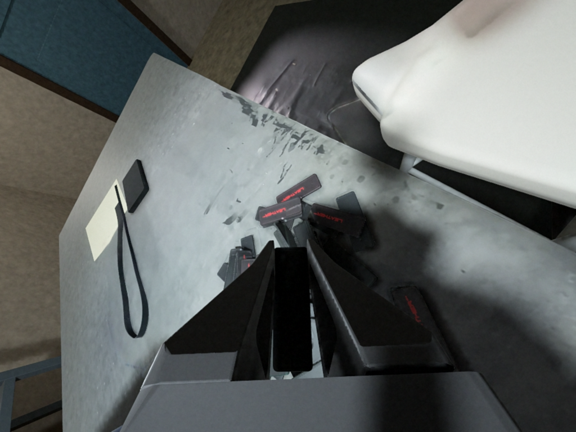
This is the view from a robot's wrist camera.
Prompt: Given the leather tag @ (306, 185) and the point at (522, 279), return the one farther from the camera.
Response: The leather tag @ (306, 185) is further away.

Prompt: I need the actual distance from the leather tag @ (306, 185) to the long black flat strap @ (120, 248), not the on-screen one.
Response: Just about 52.9 centimeters.

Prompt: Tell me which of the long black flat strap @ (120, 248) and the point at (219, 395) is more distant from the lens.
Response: The long black flat strap @ (120, 248) is more distant.

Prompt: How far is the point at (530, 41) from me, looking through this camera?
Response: Looks like 24.8 centimeters.

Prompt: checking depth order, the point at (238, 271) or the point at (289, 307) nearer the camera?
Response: Closer: the point at (289, 307)

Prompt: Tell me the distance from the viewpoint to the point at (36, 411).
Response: That's 91.5 centimeters.

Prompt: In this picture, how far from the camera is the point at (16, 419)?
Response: Somewhere near 86.8 centimeters.

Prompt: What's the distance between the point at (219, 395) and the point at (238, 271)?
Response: About 22.1 centimeters apart.

